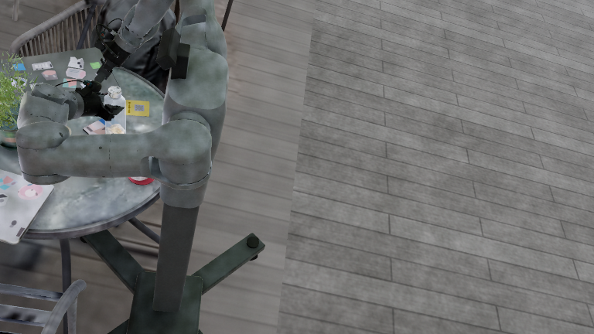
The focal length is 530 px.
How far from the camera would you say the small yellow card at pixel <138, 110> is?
187 cm
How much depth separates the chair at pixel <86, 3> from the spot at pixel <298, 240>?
43 cm
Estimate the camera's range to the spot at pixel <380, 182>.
300 cm
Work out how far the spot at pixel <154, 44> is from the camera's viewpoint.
207 cm
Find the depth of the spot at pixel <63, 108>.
129 cm
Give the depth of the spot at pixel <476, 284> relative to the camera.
270 cm
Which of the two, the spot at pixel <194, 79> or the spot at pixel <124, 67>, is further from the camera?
the spot at pixel <124, 67>
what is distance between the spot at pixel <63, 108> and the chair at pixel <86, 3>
106 cm
